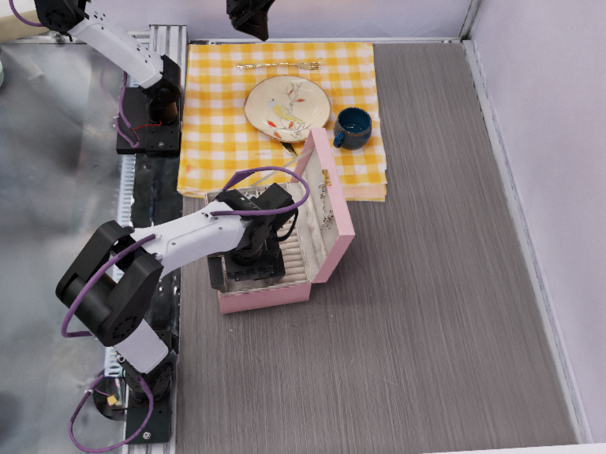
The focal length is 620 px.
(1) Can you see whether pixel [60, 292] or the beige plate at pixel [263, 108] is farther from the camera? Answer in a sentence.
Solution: Depth comparison of pixel [60, 292] and the beige plate at pixel [263, 108]: the farther is the beige plate at pixel [263, 108].
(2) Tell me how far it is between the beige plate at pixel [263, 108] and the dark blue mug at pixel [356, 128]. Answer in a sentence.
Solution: The real-world distance between the beige plate at pixel [263, 108] and the dark blue mug at pixel [356, 128] is approximately 22 cm.
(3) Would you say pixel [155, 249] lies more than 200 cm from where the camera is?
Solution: No
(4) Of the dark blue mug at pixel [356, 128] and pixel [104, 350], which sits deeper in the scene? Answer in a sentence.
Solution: Of the dark blue mug at pixel [356, 128] and pixel [104, 350], the more remote from the camera is the dark blue mug at pixel [356, 128].
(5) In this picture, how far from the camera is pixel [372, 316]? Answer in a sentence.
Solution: In this image, the depth of pixel [372, 316] is roughly 121 cm.
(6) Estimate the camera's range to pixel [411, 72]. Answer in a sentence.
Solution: In this image, the depth of pixel [411, 72] is roughly 155 cm.
